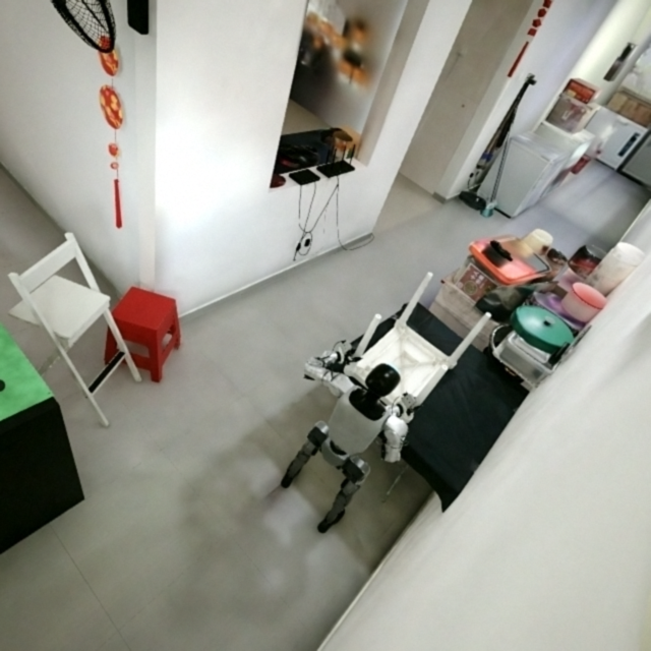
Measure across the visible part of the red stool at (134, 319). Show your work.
Physical size ≈ 41.1 cm
Endpoints: (114, 308), (171, 340)
Apparent size = √((171 − 114)² + (340 − 308)²) = 65 px
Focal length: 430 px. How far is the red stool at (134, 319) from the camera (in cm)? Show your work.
Depth = focal length × physical size ÷ apparent size = 430 × 41.1 ÷ 65 = 271.9 cm
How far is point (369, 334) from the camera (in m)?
1.998
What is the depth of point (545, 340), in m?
2.350
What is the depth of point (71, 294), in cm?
216.1
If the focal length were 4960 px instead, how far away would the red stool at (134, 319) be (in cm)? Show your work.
Depth = focal length × physical size ÷ apparent size = 4960 × 41.1 ÷ 65 = 3136.2 cm
